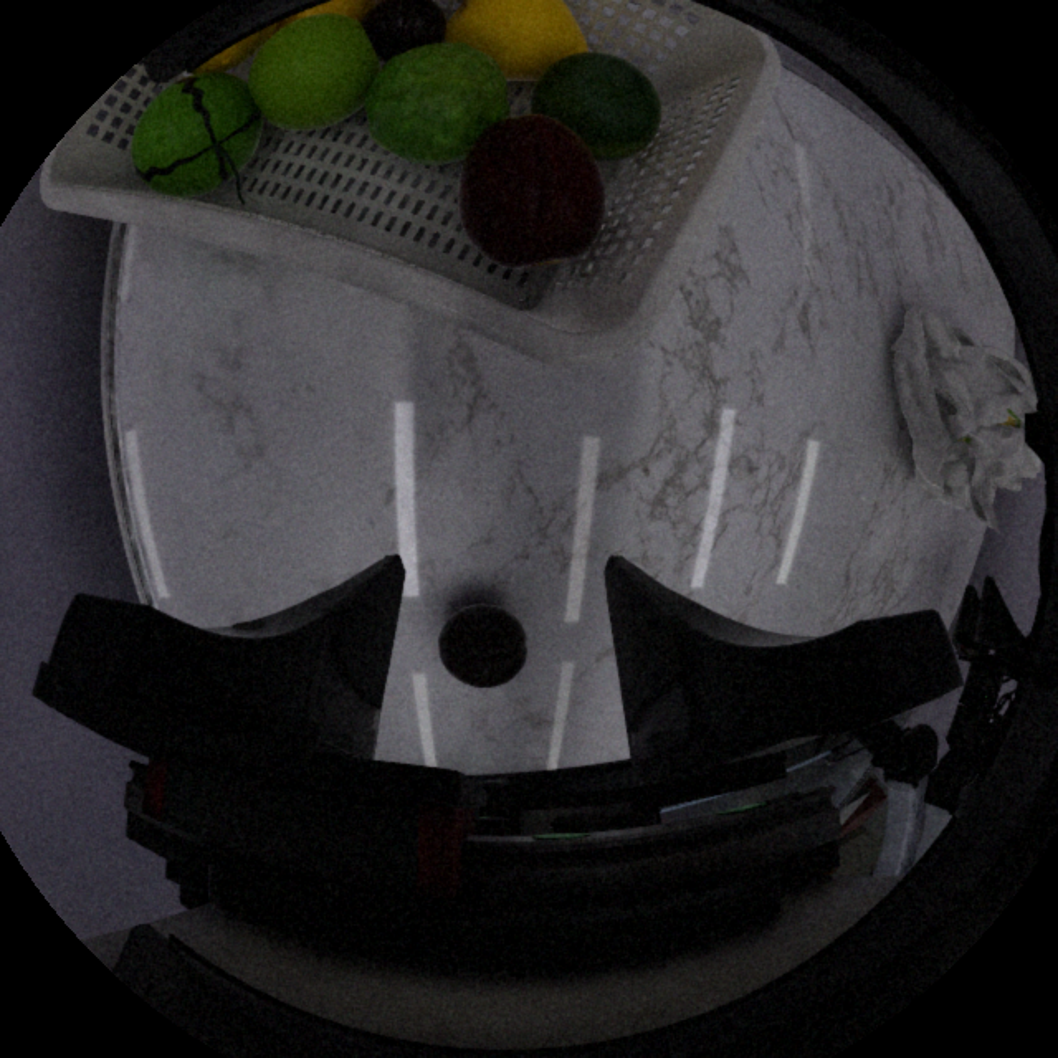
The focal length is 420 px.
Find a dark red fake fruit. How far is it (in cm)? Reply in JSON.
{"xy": [528, 200], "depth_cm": 14.1}
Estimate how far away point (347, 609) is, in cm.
9.9
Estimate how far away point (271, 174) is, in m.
0.157
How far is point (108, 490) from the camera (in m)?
0.235
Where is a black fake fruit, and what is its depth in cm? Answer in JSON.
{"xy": [483, 652], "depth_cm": 24.3}
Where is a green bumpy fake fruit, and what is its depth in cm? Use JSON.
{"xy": [445, 106], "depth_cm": 12.1}
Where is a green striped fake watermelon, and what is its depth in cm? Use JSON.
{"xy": [245, 147], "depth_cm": 12.4}
